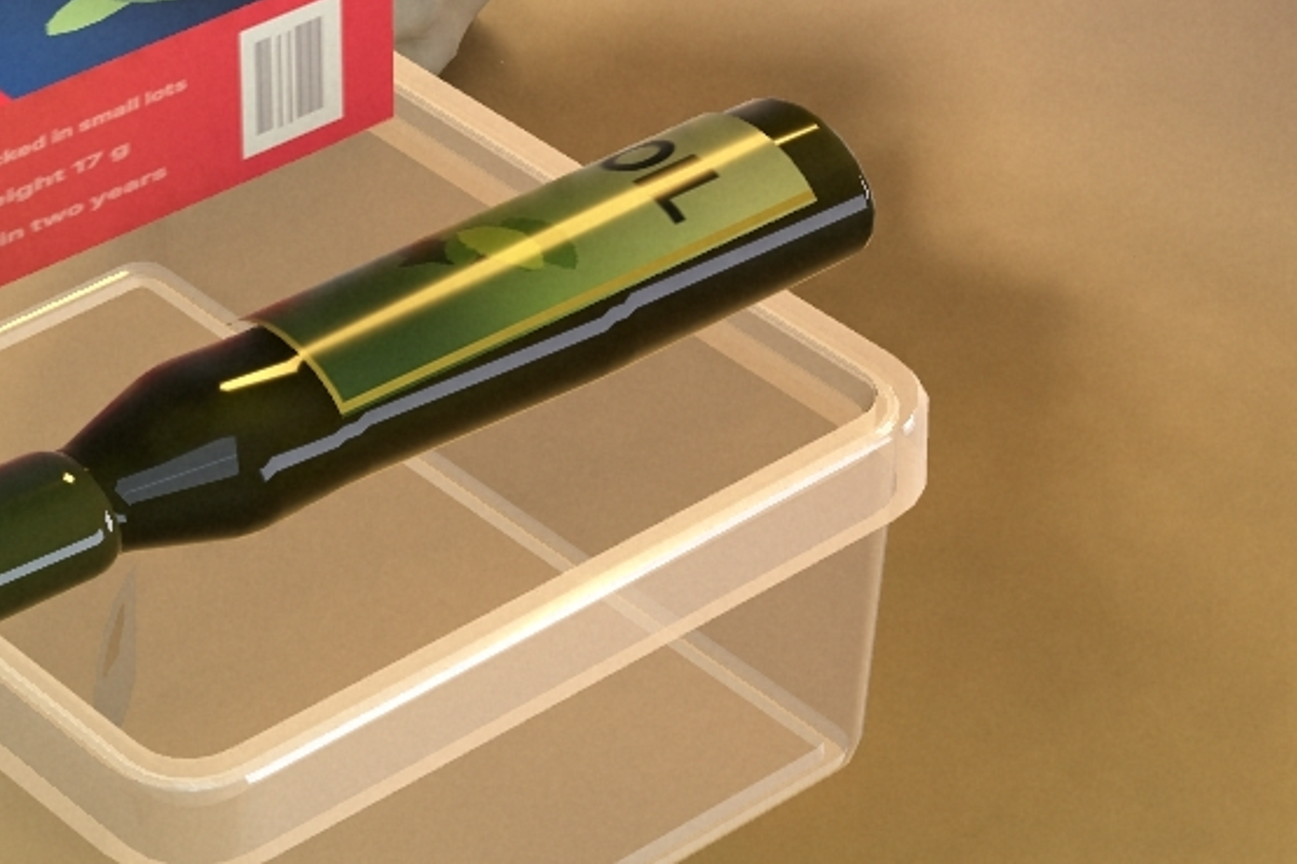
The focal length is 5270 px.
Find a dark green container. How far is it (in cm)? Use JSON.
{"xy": [588, 265], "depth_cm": 52.6}
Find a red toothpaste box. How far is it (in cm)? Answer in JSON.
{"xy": [282, 26], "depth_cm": 56.8}
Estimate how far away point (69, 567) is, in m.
0.499
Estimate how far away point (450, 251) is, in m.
0.526
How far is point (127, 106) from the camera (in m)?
0.557
